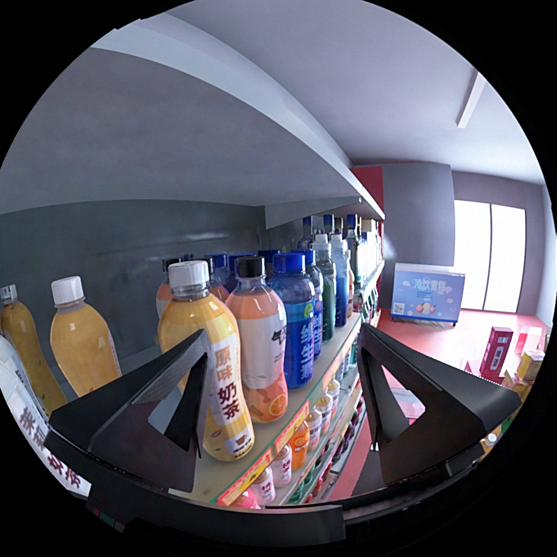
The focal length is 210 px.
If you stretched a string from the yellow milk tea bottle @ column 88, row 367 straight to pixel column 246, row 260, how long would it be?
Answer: approx 17 cm
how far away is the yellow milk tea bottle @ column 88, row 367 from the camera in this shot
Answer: About 11 cm from the camera.
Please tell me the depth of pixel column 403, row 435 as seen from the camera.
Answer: Pixel column 403, row 435 sits about 5 cm away.
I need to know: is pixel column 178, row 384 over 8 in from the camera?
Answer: No.
